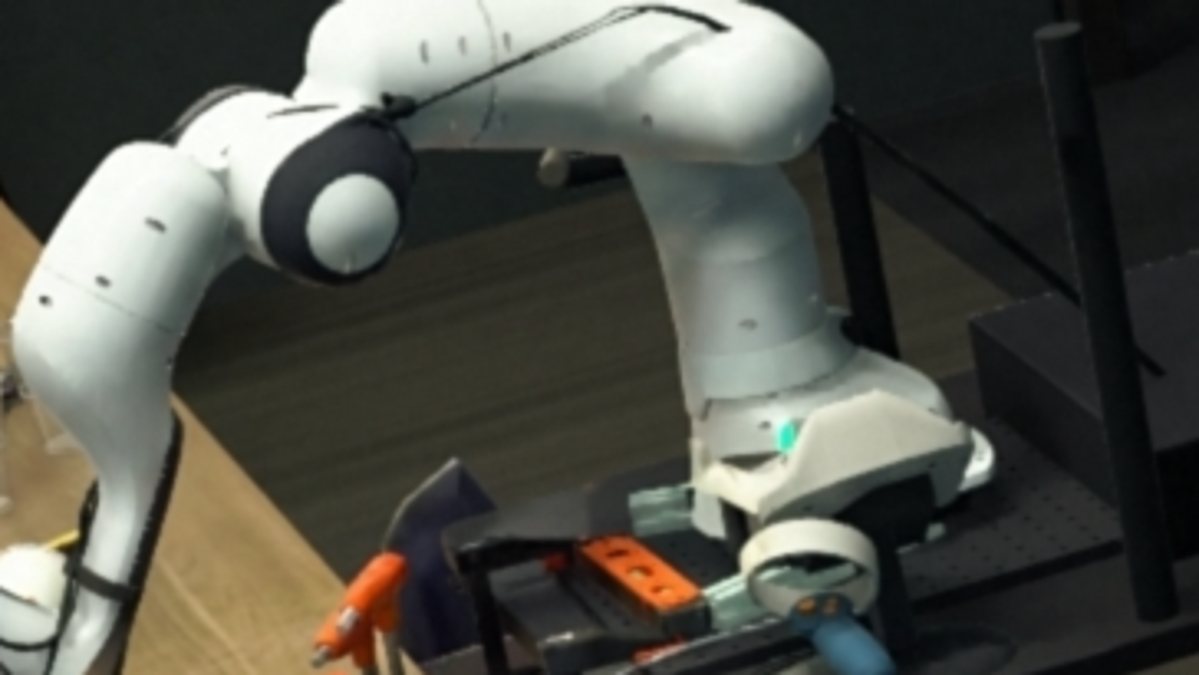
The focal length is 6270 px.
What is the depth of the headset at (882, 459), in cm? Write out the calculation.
Real span ~ 18.5 cm
Opposite edges: (718, 495), (974, 440)
Apparent span = sqrt((974 - 718)**2 + (495 - 440)**2) = 262 px
Depth = focal length * real span / apparent span = 6270 * 18.5 / 262 = 442.7 cm
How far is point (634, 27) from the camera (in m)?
4.36
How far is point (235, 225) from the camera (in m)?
4.28
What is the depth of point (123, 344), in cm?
423.1
